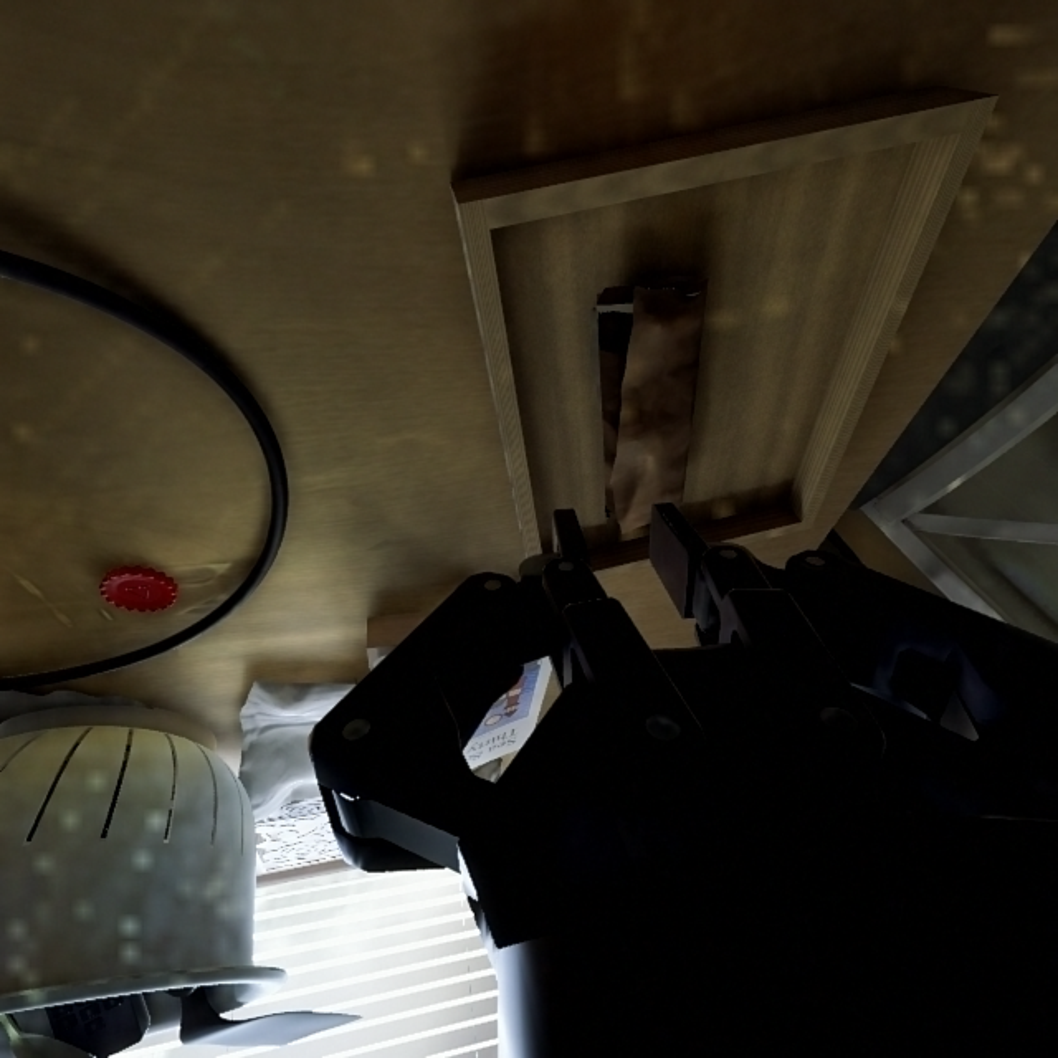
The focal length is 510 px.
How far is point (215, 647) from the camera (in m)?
0.312
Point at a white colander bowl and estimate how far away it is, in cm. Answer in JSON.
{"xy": [189, 901], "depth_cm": 27.1}
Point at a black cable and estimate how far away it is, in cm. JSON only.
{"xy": [184, 341], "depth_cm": 17.7}
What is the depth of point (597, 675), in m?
0.084
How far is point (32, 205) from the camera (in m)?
0.149
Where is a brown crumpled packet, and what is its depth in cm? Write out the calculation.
Pixel: (643, 382)
Opposite edges: (596, 397), (693, 408)
Size in the image = √((693 − 596)² + (408 − 397)²) = 98 px
Actual size ≈ 4.2 cm
Depth = focal length × actual size / size in the image = 510 × 4.2 / 98 = 21.9 cm
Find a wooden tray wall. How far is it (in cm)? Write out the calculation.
Pixel: (840, 142)
Opposite edges: (486, 206), (970, 109)
Size in the image = √((970 − 486)² + (206 − 109)²) = 494 px
Actual size ≈ 15.3 cm
Depth = focal length × actual size / size in the image = 510 × 15.3 / 494 = 15.8 cm
